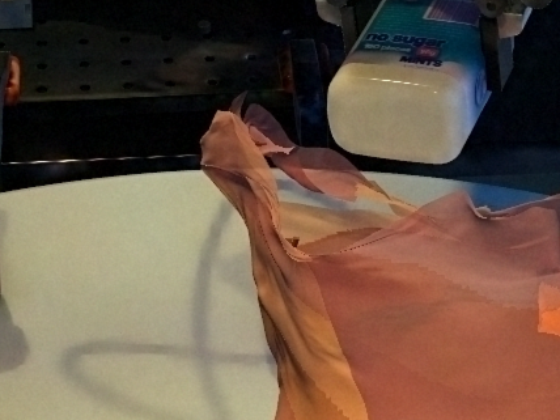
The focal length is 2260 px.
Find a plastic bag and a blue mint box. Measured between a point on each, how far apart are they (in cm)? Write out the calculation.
Plastic bag: pixel (429, 364), depth: about 93.9 cm
Blue mint box: pixel (393, 94), depth: about 94.0 cm
Difference in the image plane: about 11.3 cm
Depth difference = 94.0 - 93.9 = 0.1 cm
Total distance = sqrt(difference in the image plane^2 + depth difference^2) = sqrt(11.3^2 + 0.1^2) = 11.3 cm
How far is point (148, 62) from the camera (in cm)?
138.5
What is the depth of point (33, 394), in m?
1.049
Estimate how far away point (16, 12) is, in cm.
140.0
